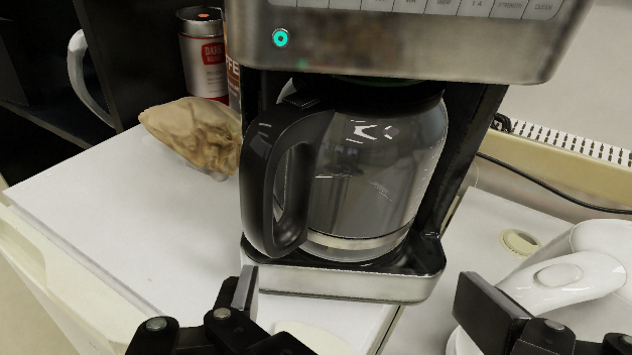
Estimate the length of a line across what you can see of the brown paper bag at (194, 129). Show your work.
Actual span ≈ 10.0 cm
Endpoints: (179, 159), (210, 100)
Span in pixels = √((210 − 179)² + (159 − 100)²) = 67 px
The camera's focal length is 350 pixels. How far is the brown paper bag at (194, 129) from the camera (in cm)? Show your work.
Distance from the camera = focal length × actual span ÷ span in pixels = 350 × 10.0 ÷ 67 = 52.2 cm
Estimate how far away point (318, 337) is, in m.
0.321
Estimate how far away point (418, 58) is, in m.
0.196
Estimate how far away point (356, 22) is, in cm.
18.6
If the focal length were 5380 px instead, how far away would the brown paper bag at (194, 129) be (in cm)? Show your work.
Distance from the camera = focal length × actual span ÷ span in pixels = 5380 × 10.0 ÷ 67 = 803.0 cm
